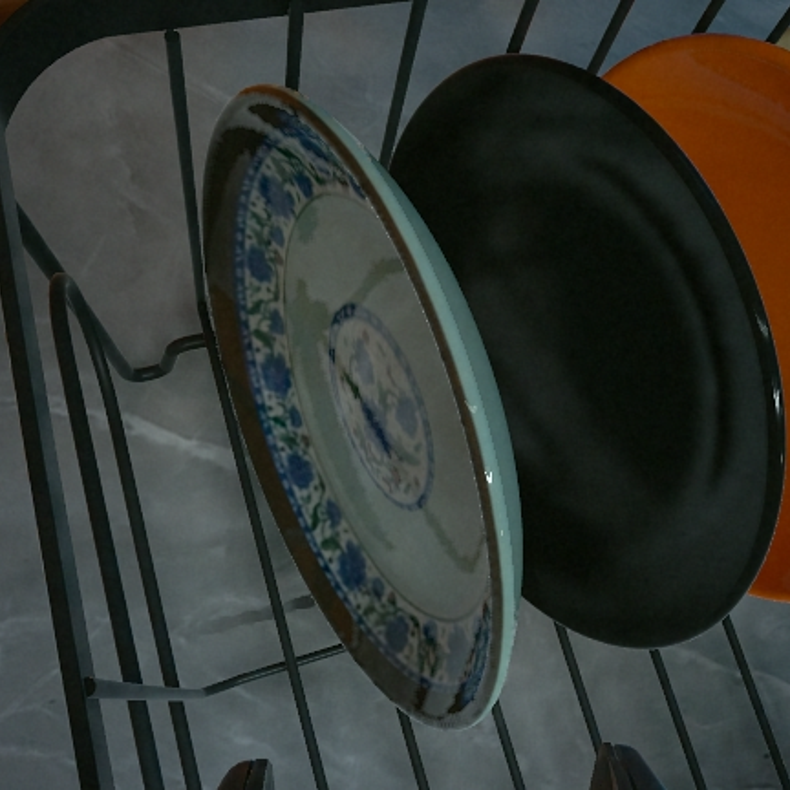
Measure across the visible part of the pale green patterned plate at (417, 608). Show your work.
Real size ≈ 13.7 cm
Edge pixels: (261, 84), (474, 725)
Size in the image = √((474 - 261)² + (725 - 84)²) = 675 px
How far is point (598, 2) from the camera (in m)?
0.404
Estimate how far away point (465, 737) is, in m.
0.291
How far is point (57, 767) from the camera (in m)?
0.266
